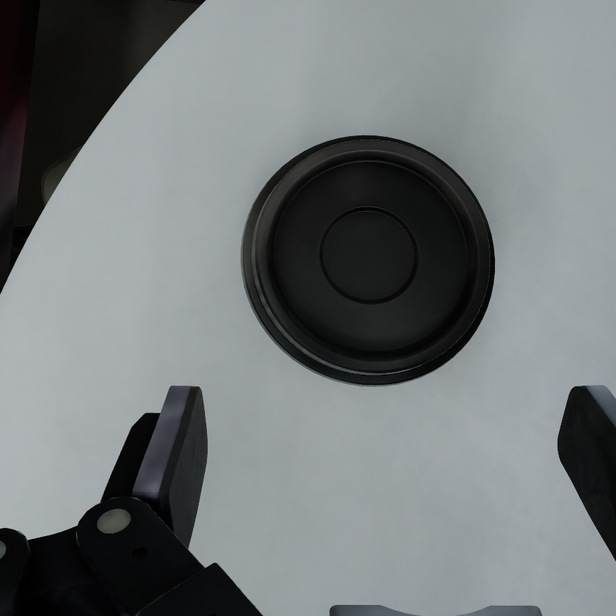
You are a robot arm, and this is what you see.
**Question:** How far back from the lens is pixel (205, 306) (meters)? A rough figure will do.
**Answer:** about 0.29 m

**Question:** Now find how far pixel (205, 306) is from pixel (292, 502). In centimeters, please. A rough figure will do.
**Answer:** about 10 cm

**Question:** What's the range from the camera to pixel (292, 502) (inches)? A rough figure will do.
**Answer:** about 11 in

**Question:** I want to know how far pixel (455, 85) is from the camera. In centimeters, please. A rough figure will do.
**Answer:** about 29 cm

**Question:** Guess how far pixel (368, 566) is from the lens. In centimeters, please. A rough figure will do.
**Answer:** about 29 cm

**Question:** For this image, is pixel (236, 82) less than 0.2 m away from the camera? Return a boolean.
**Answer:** false

